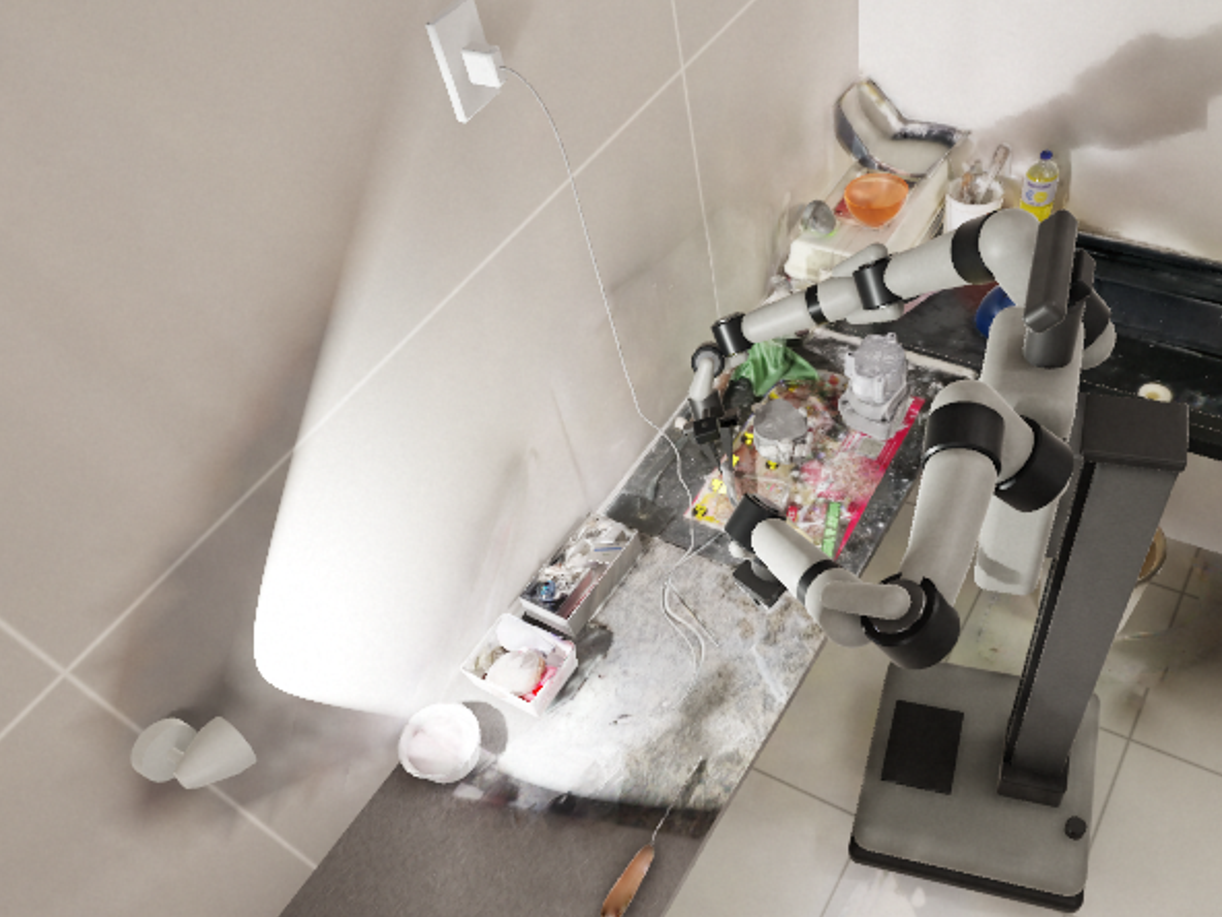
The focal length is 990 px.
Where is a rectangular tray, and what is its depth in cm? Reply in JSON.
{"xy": [558, 620], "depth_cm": 161.3}
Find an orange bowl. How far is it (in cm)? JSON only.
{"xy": [880, 197], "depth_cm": 198.1}
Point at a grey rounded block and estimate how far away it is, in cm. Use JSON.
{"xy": [791, 434], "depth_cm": 175.0}
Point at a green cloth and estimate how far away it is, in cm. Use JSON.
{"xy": [775, 366], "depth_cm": 193.1}
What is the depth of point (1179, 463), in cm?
123.6
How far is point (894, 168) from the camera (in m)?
2.035
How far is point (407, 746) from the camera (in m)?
1.509
